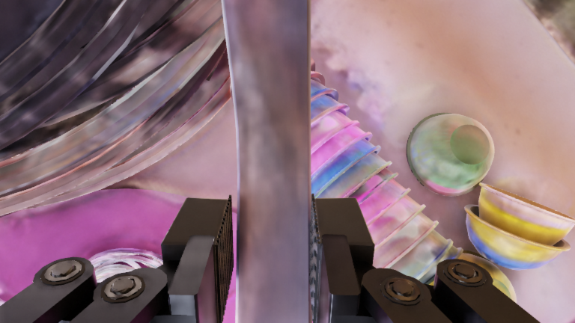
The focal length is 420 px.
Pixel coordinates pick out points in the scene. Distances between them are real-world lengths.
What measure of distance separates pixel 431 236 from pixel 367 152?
60 millimetres

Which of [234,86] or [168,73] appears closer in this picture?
[234,86]

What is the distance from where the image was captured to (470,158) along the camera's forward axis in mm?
263

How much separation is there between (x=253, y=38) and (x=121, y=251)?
0.677 ft

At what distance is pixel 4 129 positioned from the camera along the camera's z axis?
0.176 metres

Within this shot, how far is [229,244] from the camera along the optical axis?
3.17 inches

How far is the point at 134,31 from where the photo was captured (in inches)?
7.26

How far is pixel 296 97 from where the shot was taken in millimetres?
84

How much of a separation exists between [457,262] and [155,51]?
0.165 meters

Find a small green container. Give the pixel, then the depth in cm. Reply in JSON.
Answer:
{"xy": [436, 148], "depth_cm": 26.9}

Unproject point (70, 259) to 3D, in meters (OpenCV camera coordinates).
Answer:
(-0.031, 0.014, 0.060)

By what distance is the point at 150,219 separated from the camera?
26.3 centimetres

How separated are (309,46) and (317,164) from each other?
0.144 meters

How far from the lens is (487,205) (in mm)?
262

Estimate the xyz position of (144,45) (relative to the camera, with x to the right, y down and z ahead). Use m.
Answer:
(-0.065, -0.052, 0.188)

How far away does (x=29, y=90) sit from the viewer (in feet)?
0.600

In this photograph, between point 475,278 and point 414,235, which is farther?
point 414,235

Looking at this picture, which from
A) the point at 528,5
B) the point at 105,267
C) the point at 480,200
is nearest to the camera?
the point at 105,267
